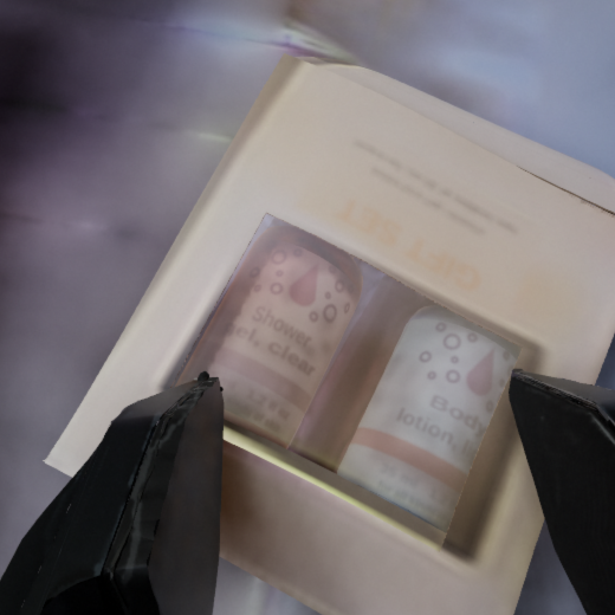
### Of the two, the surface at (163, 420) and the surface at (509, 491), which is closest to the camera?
the surface at (163, 420)

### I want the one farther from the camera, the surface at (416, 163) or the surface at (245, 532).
the surface at (416, 163)

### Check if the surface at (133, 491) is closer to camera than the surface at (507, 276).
yes

